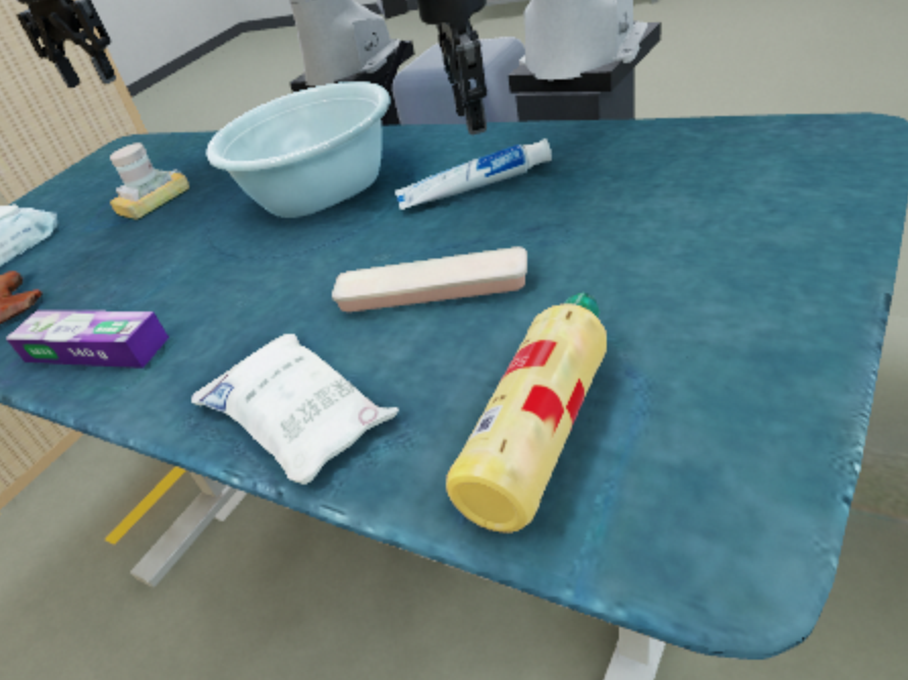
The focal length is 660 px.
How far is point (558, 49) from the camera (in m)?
0.982
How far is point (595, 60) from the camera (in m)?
0.982
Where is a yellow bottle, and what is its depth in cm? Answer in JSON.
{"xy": [558, 349], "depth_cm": 49.8}
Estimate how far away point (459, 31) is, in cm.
70.7
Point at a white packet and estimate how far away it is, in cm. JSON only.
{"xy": [292, 393], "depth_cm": 59.1}
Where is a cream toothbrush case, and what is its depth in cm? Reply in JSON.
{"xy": [385, 300], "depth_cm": 69.5}
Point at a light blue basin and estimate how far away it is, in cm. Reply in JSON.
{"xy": [298, 161], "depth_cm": 83.7}
